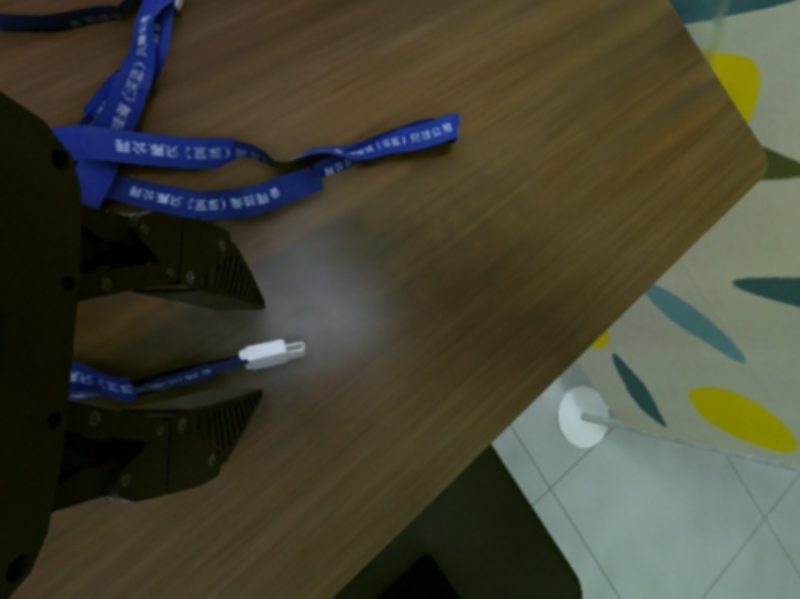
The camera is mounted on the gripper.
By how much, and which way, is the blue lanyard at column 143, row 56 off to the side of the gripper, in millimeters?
left 87

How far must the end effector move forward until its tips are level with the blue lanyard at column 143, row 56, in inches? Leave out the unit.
1.0

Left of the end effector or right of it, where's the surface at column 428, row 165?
right

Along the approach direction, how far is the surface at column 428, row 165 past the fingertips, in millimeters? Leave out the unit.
103

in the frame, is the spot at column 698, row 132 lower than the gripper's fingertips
no

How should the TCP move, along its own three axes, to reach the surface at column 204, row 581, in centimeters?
left 3.9, then down 14.5, then forward 5.4

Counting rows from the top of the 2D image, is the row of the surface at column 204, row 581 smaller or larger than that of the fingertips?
larger

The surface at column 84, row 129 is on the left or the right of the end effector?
left

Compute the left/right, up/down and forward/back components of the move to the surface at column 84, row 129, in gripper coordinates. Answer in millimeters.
left 108, then up 133, then forward 9

